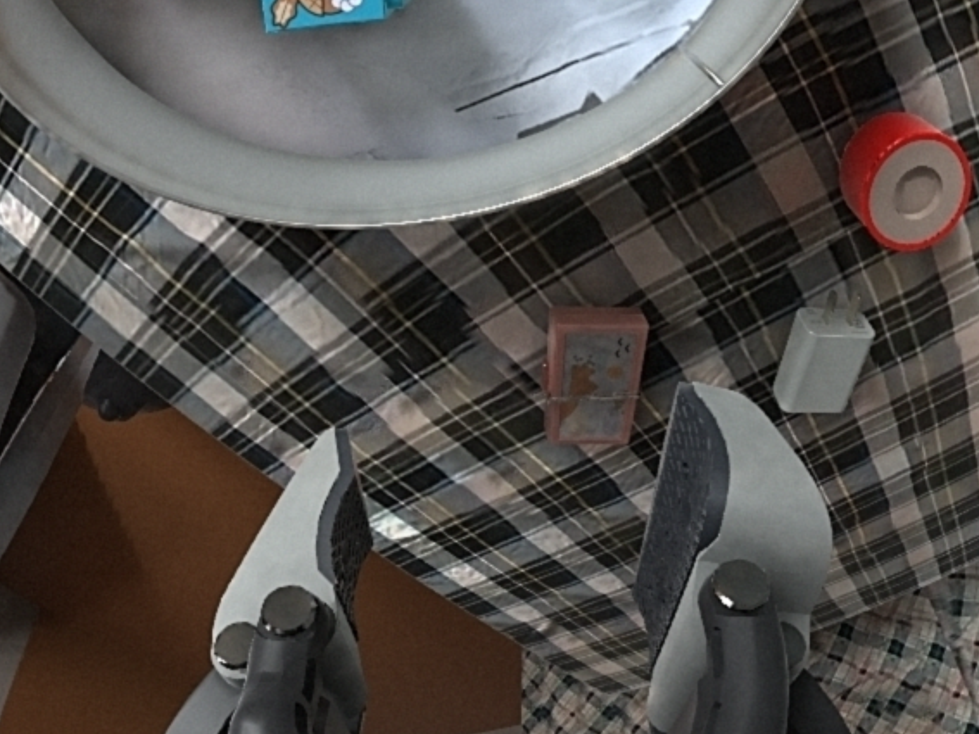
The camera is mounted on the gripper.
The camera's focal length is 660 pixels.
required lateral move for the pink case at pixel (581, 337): Right
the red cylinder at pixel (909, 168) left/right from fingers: Right 153 mm
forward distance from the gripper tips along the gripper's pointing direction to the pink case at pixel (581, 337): 128 mm
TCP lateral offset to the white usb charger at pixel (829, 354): Right 149 mm
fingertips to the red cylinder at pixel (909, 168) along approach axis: 116 mm
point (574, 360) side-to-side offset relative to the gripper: Right 33 mm
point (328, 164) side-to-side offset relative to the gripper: Left 63 mm
